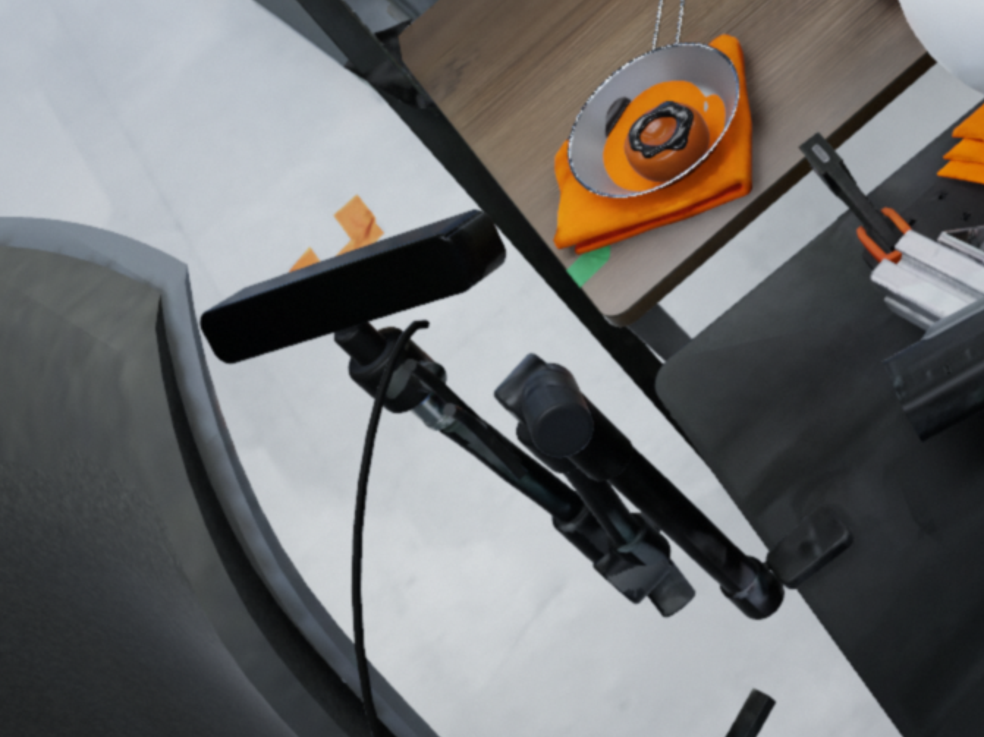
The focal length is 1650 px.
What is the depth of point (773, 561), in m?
0.943
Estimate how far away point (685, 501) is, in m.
0.856
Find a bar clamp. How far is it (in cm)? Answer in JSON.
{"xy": [883, 224], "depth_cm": 100.7}
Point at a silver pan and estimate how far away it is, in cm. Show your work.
Position in the image: (626, 81)
Edges: (603, 196), (706, 44)
Span in the image = √((706 - 603)² + (196 - 44)²) = 184 px
Physical span ≈ 13.5 cm
Distance from the camera = focal length × physical span / span in the image = 1650 × 13.5 / 184 = 121.1 cm
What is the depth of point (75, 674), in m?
0.942
